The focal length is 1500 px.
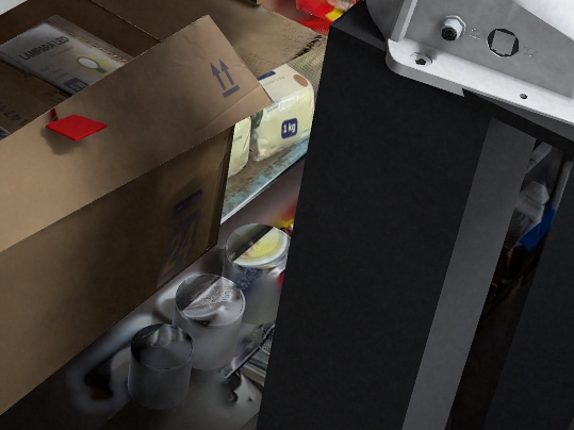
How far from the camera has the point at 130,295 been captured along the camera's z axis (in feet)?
5.307

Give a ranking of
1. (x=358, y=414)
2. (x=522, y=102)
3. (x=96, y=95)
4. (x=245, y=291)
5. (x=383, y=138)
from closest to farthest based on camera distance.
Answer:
(x=522, y=102)
(x=383, y=138)
(x=358, y=414)
(x=96, y=95)
(x=245, y=291)

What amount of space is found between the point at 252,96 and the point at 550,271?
95.6cm

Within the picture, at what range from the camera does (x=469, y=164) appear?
3.670 feet

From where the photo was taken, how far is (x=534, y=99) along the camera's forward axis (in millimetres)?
1061

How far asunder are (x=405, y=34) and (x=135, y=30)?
0.608 metres

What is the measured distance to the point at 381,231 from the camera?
1.206 metres

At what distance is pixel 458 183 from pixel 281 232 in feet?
3.136

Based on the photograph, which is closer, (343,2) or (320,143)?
(320,143)

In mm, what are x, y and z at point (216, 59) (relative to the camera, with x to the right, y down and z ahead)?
(-72, -159, 1535)

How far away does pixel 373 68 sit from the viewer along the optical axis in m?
1.120

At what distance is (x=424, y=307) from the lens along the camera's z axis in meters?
1.225

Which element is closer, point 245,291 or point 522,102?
point 522,102

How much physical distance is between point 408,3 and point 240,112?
49.5 cm

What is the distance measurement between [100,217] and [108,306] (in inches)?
5.70

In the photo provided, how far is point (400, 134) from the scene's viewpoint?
114.0 cm

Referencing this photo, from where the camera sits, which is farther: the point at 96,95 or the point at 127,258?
the point at 127,258

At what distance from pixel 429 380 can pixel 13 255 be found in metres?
0.395

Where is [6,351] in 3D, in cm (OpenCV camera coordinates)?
(-27.1, 13.3, 145.8)

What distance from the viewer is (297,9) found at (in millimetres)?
1828

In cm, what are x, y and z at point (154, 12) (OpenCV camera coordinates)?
(-14.1, -21.6, 160.6)

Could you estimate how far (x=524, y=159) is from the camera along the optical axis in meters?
1.246

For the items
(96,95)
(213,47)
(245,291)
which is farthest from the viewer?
(245,291)
